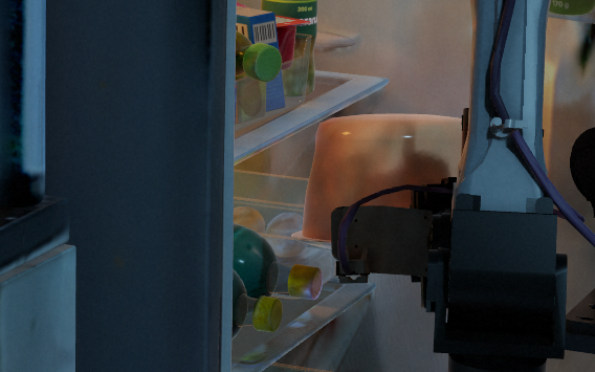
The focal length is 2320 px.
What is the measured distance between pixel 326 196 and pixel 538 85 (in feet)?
1.52

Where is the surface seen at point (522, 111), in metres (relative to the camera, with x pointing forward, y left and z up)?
(1.478, -0.144, 0.048)

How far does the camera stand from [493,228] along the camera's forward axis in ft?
4.76

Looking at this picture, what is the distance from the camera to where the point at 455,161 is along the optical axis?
75.51 inches

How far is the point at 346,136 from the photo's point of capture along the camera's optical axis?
1917 mm

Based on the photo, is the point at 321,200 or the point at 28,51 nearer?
the point at 28,51

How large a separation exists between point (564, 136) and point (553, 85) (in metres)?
0.05

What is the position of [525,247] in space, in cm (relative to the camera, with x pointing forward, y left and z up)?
(144.5, -14.2, -3.9)

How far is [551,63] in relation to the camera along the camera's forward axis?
2147 millimetres

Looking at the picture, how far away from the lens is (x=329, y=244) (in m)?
1.91

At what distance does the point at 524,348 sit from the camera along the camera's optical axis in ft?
4.73

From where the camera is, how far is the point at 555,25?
7.012ft

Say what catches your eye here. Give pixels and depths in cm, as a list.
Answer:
- slim bottle [22, 58]: 155.3 cm

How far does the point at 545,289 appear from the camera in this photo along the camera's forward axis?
144.0 cm

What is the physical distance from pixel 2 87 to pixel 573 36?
2.394ft

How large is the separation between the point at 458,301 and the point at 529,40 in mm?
179
